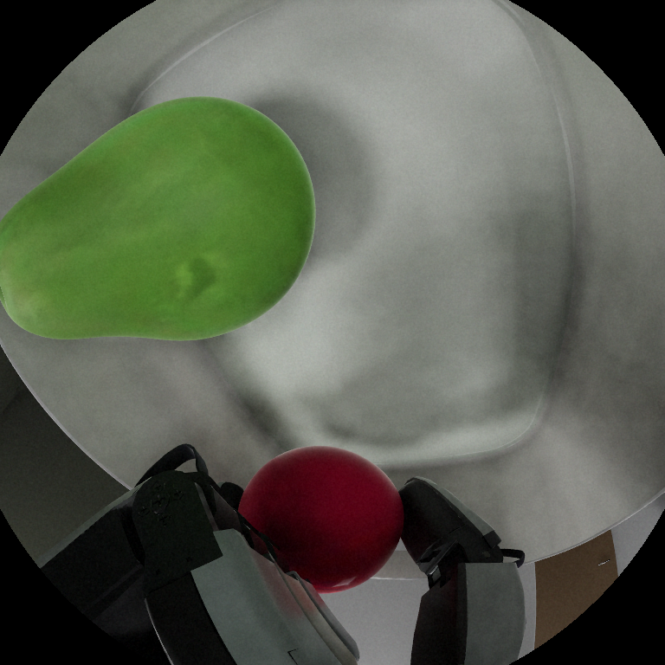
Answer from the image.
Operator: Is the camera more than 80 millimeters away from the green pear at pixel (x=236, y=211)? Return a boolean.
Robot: False
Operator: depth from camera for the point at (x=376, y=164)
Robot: 73 millimeters
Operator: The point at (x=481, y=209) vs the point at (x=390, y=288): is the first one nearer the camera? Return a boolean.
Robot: True
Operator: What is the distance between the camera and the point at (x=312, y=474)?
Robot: 84 millimeters
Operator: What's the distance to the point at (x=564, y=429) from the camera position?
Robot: 93 millimeters
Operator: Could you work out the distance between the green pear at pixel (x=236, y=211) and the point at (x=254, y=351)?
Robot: 98 millimeters
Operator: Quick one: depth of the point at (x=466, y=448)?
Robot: 150 millimeters
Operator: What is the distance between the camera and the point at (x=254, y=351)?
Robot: 132 millimeters
